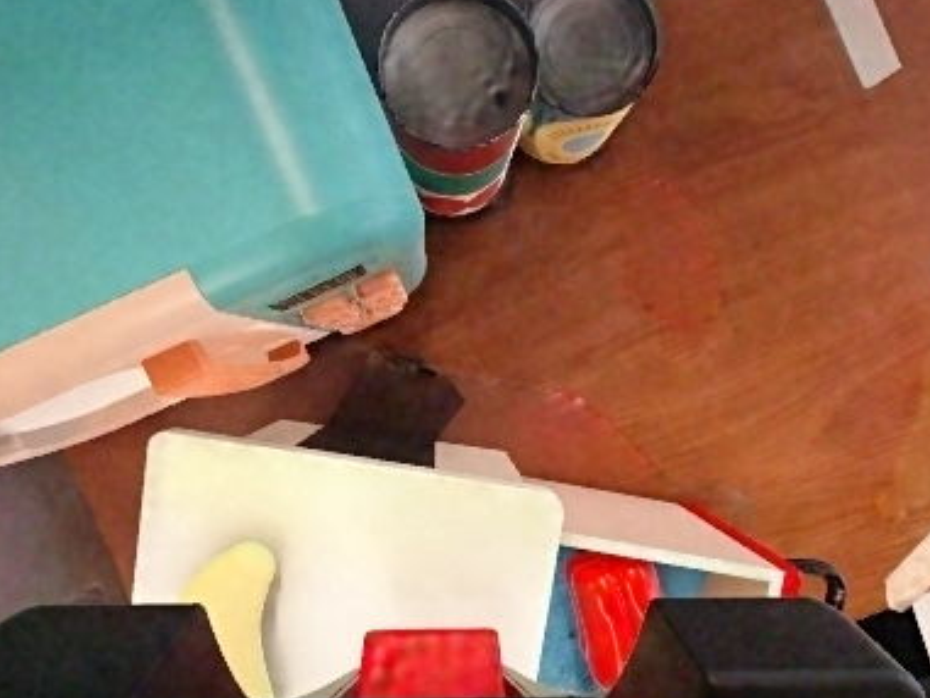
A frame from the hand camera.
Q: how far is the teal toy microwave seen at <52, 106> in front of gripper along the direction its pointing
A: 24 mm.
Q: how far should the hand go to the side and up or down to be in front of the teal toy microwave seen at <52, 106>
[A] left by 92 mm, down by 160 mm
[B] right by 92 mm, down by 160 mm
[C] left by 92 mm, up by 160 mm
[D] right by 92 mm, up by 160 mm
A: [C] left by 92 mm, up by 160 mm
